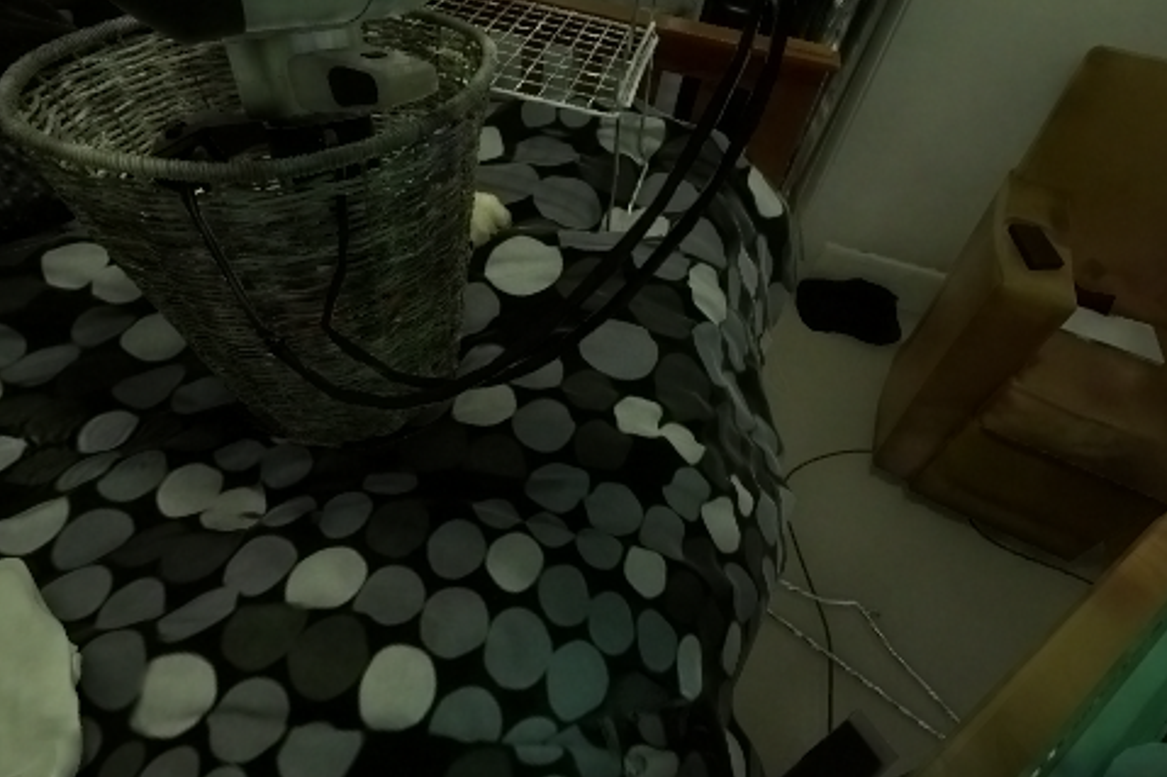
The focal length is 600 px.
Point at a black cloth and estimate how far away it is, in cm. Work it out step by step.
Position in the image: (853, 315)
Edge pixels: (797, 295), (896, 318)
Size in the image = √((896 − 797)² + (318 − 295)²) = 102 px
Real size ≈ 30.2 cm
Depth = focal length × real size ÷ size in the image = 600 × 30.2 ÷ 102 = 177.6 cm
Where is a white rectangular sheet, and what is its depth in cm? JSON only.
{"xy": [1126, 337], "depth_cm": 126.9}
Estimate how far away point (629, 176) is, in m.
0.857
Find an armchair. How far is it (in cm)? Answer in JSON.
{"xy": [1148, 230], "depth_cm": 127.0}
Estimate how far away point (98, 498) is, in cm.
41.8
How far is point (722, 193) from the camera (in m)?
0.906
